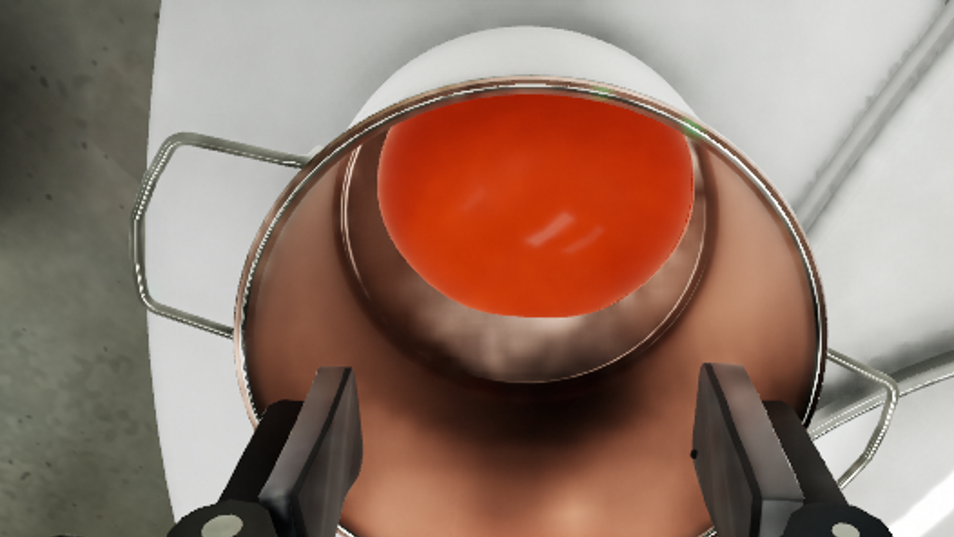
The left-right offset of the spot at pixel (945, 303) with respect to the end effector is 98 millimetres to the right.
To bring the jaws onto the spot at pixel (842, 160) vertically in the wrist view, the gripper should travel 27 millimetres up.
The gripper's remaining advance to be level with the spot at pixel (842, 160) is 52 millimetres.
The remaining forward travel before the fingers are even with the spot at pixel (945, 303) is 50 millimetres.
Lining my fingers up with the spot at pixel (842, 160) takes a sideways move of 68 millimetres to the right.
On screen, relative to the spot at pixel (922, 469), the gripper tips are higher.
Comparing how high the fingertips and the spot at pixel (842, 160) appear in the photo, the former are lower.
